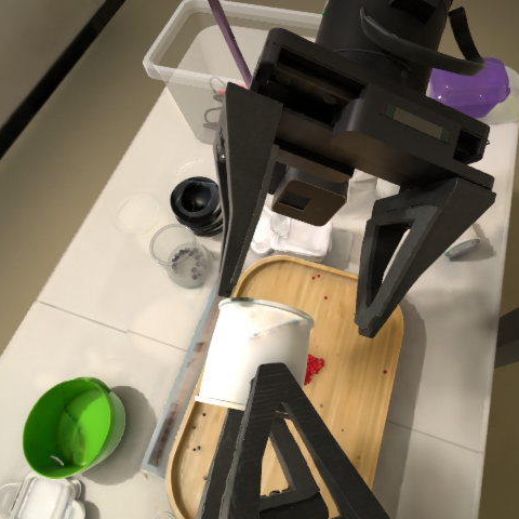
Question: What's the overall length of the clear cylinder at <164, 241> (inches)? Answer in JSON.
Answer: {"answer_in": 3.6}

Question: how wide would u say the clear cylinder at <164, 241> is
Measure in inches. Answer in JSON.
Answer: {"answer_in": 2.2}

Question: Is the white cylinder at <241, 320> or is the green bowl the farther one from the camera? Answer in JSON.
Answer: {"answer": "green bowl"}

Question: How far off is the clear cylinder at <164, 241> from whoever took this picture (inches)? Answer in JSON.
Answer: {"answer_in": 19.2}

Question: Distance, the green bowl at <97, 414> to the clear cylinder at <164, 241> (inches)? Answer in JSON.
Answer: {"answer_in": 9.0}

